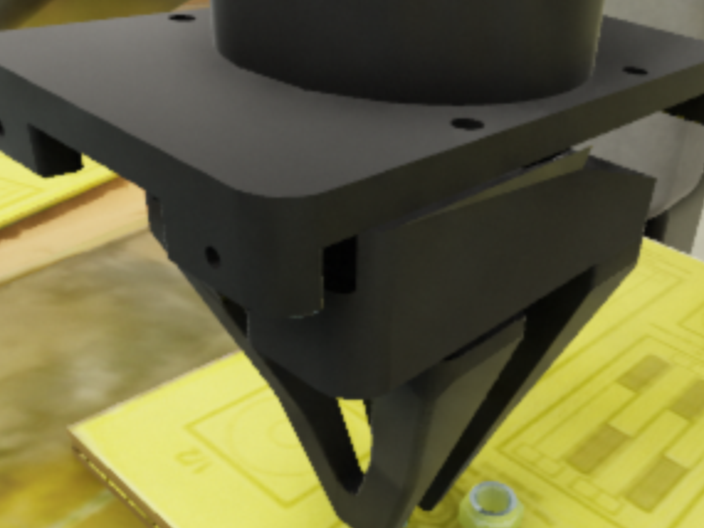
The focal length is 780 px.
Operator: The spot at x=384, y=378 is less than 6 cm from camera, true?
Robot: No
Operator: Distance of the spot at x=300, y=470 from the lens?
Robot: About 19 cm.
Operator: Which is closer to where the photo was taken from, the spot at x=359, y=240 or the spot at x=35, y=186?
Robot: That would be the spot at x=359, y=240.
Operator: depth check: the spot at x=16, y=173 vs the spot at x=272, y=398, which is farther
Robot: the spot at x=16, y=173
Operator: Based on this photo, what's the distance between the spot at x=16, y=173 and the spot at x=272, y=398?
Robot: Just about 18 cm.
Operator: i need the depth for the spot at x=8, y=206
Robot: Roughly 32 cm.
